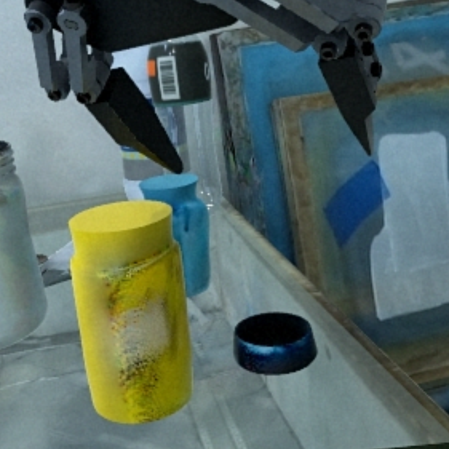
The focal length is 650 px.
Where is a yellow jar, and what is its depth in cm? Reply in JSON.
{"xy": [135, 235], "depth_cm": 31.2}
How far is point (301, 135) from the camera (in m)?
0.91
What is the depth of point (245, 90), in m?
0.94
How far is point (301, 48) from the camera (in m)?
0.20
